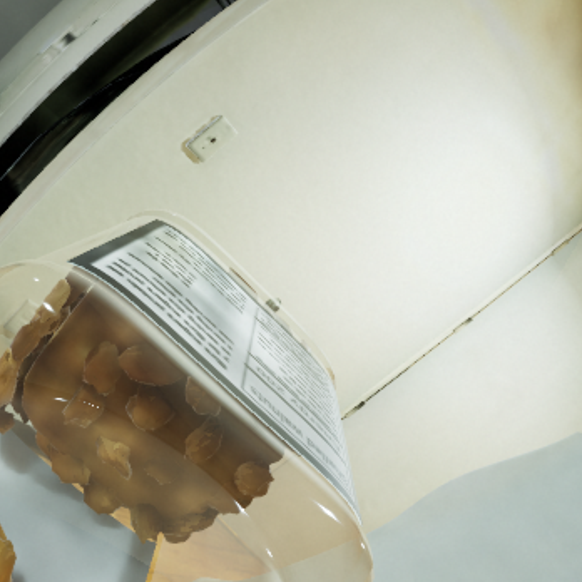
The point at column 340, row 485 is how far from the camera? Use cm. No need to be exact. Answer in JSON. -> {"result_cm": 12}
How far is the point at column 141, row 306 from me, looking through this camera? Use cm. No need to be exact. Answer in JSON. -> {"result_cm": 11}
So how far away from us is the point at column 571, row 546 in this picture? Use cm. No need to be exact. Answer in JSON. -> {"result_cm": 21}
